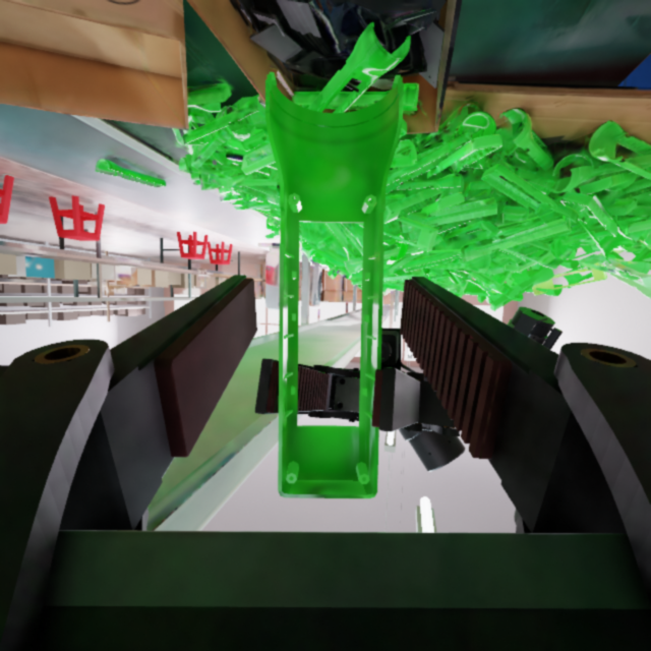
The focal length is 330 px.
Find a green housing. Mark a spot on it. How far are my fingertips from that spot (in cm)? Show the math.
Where the fingertips would meet: at (328, 303), depth ~ 12.6 cm
Green housing: at (341, 151), depth ~ 14.9 cm
Ahead = object depth - fingertip depth = 14.9 - 12.6 = 2.3 cm
Right of the fingertips ~ 0.6 cm
Down from the fingertips ~ -7.2 cm
Distance = sqrt(ahead**2 + right**2 + down**2) = sqrt(2.3**2 + 0.6**2 + (-7.2)**2) = 7.6 cm
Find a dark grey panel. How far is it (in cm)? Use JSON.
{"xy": [280, 47], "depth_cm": 36.1}
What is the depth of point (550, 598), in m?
0.021
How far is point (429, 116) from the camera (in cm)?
44.7
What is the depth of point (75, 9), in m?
0.272
